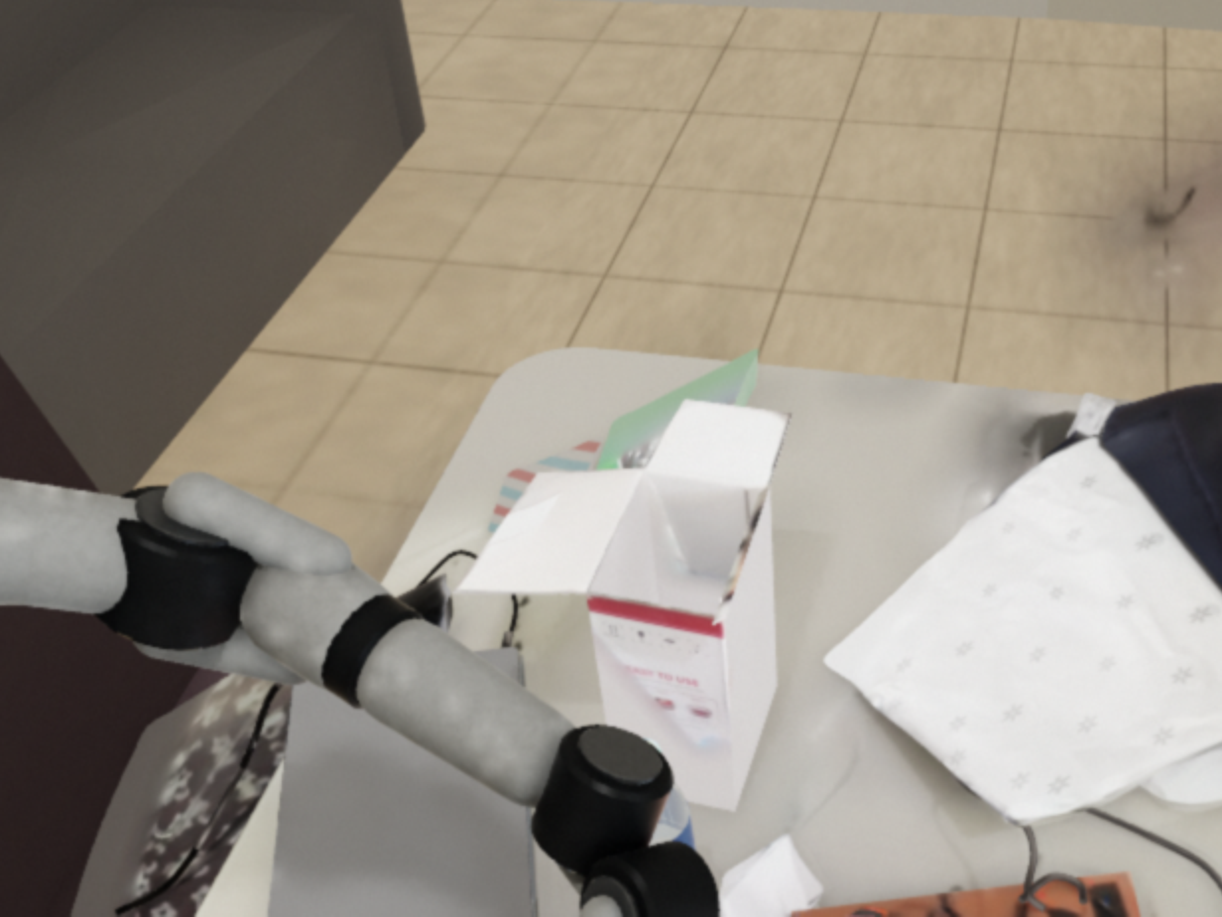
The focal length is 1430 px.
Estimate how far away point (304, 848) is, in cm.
116.3
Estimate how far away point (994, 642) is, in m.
1.307
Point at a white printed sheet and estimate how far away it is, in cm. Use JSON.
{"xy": [1082, 590], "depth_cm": 130.3}
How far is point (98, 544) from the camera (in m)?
0.783
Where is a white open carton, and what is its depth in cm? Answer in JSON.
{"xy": [663, 530], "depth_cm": 121.5}
